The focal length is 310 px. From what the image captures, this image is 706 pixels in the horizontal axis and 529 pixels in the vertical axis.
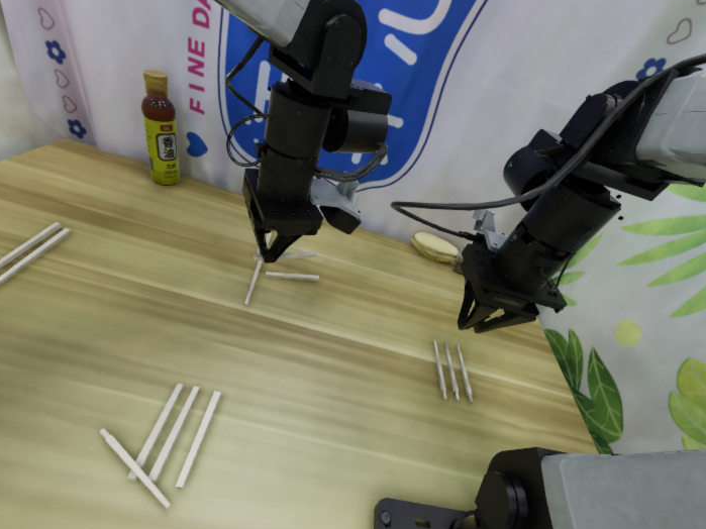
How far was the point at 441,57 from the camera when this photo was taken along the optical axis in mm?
469

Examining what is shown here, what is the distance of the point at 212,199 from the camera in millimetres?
593

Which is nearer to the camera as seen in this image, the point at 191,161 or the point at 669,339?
the point at 669,339

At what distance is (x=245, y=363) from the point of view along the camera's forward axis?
37.5 centimetres

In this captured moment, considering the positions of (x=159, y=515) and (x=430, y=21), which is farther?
(x=430, y=21)

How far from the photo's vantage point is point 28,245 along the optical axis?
1.309ft

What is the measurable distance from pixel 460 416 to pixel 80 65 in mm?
820

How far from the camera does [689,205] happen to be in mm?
391

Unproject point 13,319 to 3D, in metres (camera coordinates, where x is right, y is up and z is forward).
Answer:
(-0.370, -0.059, 0.335)

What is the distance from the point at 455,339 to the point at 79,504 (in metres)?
0.468

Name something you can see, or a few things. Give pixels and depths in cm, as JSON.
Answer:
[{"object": "utensil", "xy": [436, 248], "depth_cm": 63.8}, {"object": "condiment bottle", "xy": [155, 127], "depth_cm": 50.6}]

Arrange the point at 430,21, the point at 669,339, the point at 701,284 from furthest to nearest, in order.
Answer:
the point at 430,21 > the point at 669,339 > the point at 701,284

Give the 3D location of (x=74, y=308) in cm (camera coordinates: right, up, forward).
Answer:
(-32.9, -5.1, 36.3)

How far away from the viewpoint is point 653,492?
15.7 centimetres

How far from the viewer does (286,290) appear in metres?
0.478

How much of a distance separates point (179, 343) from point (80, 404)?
98mm

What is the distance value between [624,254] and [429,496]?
0.440 metres

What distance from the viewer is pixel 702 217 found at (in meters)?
0.373
